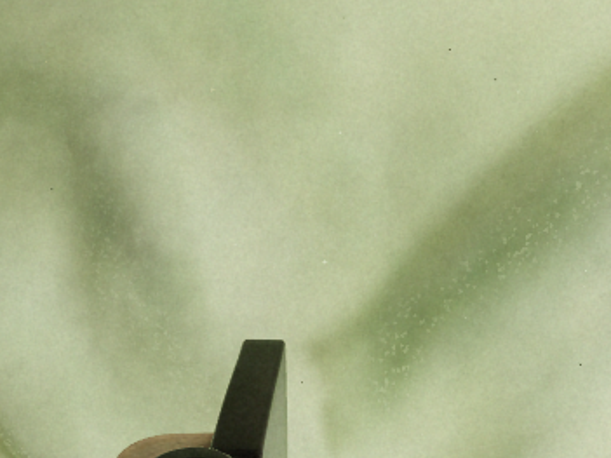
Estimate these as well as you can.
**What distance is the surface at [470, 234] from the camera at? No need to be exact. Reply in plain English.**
Maybe 8 in.

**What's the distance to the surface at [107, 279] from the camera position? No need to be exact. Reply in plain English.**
The depth is 8 in.

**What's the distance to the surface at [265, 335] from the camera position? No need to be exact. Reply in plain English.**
Approximately 8 in.

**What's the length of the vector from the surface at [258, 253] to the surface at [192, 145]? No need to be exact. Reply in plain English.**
It comes to 1 in.

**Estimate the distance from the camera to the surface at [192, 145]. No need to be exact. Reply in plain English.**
Approximately 8 in.

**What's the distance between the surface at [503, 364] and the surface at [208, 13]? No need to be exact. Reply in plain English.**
Just about 4 in.

